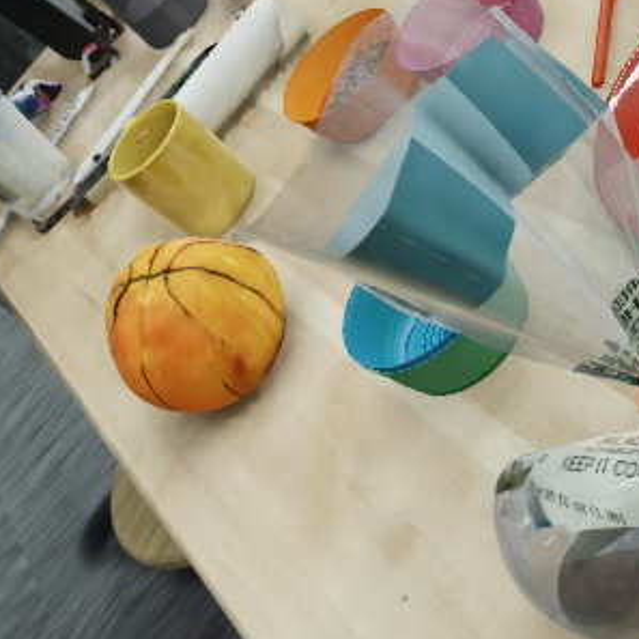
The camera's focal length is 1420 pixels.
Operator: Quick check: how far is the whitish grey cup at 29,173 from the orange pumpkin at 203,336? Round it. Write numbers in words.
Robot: two feet
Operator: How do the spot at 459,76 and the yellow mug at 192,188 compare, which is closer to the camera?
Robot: the spot at 459,76
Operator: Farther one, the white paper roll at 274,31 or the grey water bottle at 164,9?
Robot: the grey water bottle
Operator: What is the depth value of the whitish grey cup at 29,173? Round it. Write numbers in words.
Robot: five feet
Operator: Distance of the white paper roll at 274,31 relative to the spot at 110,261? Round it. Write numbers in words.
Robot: one foot
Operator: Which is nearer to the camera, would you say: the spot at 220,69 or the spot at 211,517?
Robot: the spot at 211,517
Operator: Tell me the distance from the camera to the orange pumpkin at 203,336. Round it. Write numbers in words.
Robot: three feet
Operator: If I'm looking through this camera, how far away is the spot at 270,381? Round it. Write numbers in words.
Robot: three feet
